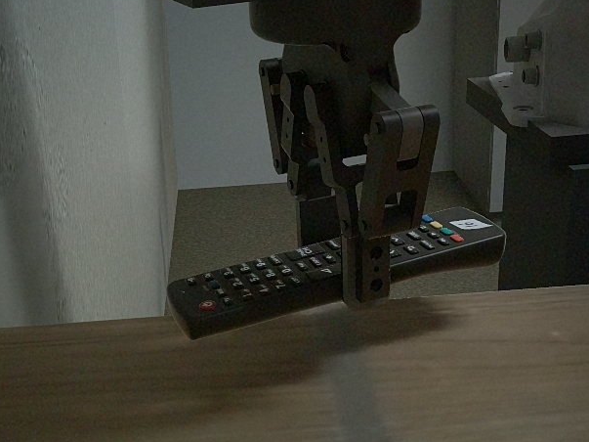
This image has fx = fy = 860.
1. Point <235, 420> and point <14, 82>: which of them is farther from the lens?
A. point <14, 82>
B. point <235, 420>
A
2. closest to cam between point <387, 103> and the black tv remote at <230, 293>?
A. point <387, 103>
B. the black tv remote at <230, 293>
A
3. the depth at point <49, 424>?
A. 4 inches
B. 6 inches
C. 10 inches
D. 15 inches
D
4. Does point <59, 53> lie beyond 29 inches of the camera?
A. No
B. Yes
B
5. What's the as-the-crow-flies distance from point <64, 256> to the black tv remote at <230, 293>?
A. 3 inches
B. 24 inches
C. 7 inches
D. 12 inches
B
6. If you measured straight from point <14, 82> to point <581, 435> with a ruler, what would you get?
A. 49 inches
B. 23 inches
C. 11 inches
B
